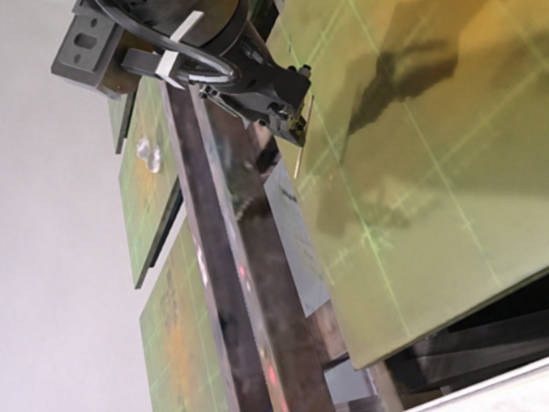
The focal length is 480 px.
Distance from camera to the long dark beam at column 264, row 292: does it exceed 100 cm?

no

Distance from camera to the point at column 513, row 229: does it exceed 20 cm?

yes

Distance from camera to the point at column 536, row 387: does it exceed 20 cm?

yes

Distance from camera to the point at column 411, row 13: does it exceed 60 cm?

no

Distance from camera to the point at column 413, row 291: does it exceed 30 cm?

yes

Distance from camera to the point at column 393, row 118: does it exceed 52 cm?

no

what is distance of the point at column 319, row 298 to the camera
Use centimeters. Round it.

~225 cm

